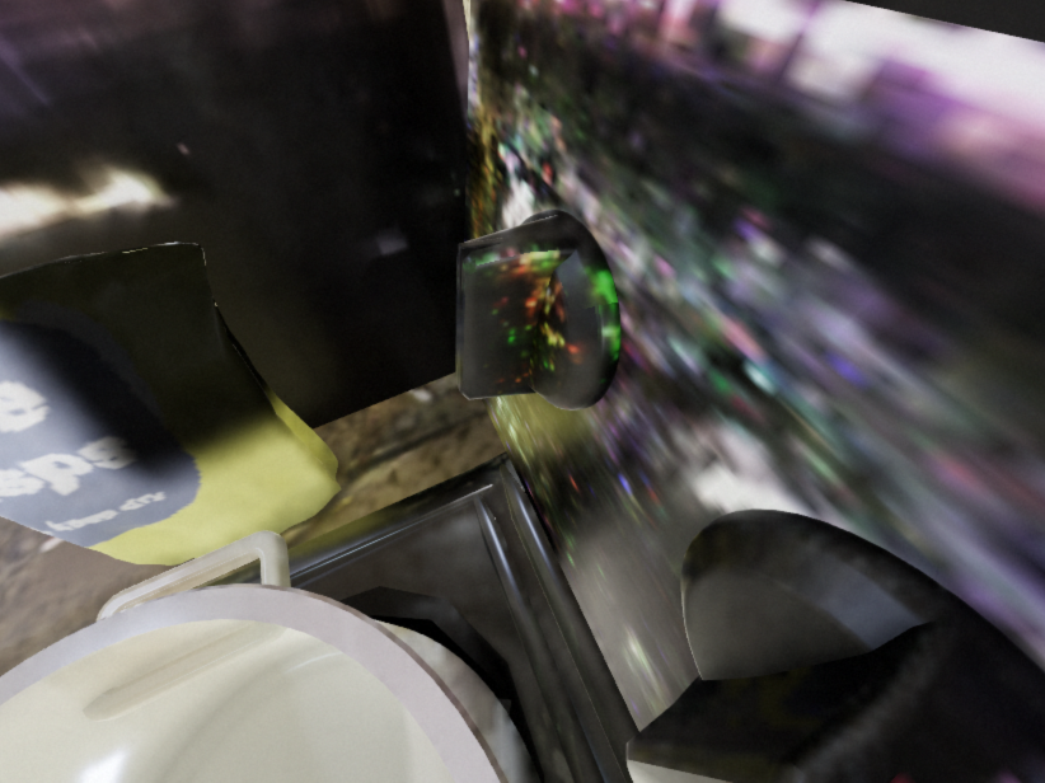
### For a two-finger grasp, how wide is the burner knob at x=553, y=287?
That'd be about 3 cm.

### If I'm looking through this camera, how far away is the burner knob at x=553, y=287?
I'd estimate 7 cm.

